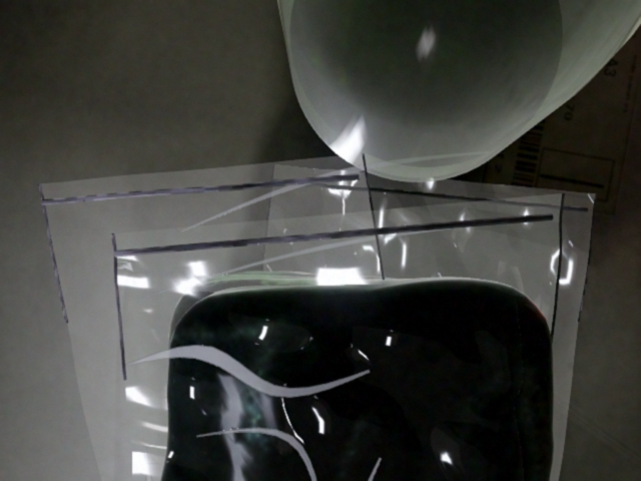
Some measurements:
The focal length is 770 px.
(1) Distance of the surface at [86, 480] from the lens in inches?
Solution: 8.6
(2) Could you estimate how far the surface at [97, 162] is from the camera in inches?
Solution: 8.8
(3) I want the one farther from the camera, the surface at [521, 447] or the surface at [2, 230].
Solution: surface at [2, 230]
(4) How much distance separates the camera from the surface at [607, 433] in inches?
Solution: 8.6
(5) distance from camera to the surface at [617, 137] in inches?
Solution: 8.8
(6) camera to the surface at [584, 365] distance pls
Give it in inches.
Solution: 8.6
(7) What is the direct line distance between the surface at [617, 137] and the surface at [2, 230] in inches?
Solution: 7.1
